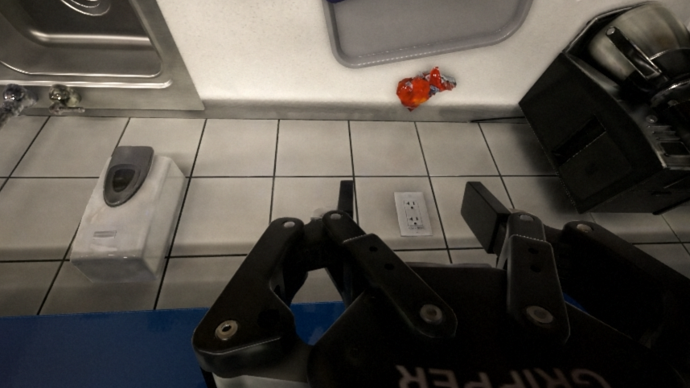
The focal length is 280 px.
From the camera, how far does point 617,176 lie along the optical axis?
1.807 ft

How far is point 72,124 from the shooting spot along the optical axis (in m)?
0.74

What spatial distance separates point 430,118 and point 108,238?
826 mm

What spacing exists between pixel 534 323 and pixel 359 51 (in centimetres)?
68.2

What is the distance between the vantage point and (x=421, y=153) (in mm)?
787

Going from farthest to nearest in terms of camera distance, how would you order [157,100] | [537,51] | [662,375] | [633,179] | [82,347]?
[157,100] → [537,51] → [633,179] → [82,347] → [662,375]

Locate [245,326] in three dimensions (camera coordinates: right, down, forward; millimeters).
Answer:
(-24, 32, 69)

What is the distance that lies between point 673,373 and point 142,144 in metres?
0.91

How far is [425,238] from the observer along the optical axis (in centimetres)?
65.3

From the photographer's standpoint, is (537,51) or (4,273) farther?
(537,51)

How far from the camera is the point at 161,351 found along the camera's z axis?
19.2 cm

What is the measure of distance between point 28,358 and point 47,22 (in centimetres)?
87.5

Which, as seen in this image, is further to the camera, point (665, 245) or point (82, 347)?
point (665, 245)

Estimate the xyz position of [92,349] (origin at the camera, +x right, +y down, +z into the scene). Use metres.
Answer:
(-0.171, 0.105, 0.190)

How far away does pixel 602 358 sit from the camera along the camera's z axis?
64 mm

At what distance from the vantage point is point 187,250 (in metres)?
0.59

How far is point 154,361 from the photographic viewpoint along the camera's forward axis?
0.19 metres
